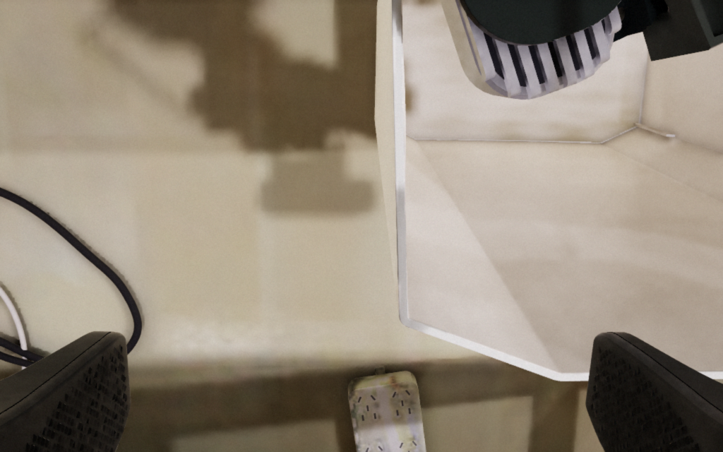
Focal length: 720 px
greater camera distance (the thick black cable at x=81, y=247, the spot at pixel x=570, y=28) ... the thick black cable at x=81, y=247
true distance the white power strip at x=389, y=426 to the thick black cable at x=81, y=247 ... 357 mm
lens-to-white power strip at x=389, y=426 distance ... 745 mm
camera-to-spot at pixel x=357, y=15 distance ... 669 mm
